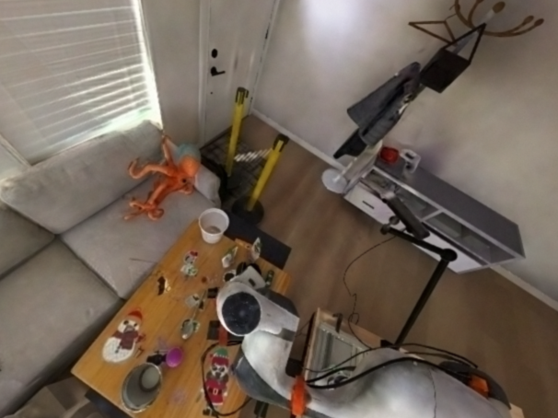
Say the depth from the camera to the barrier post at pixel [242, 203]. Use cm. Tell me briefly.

Roughly 205.1 cm.

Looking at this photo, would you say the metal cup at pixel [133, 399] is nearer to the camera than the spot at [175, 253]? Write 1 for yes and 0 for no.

1

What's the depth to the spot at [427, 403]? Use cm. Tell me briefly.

Maybe 36.1 cm.

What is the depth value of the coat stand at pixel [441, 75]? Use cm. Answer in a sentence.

It's about 150.6 cm away.

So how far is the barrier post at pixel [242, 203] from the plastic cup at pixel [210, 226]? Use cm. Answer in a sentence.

That's roughly 115.9 cm.

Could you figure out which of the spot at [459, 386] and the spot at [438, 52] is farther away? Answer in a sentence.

The spot at [438, 52] is further away.

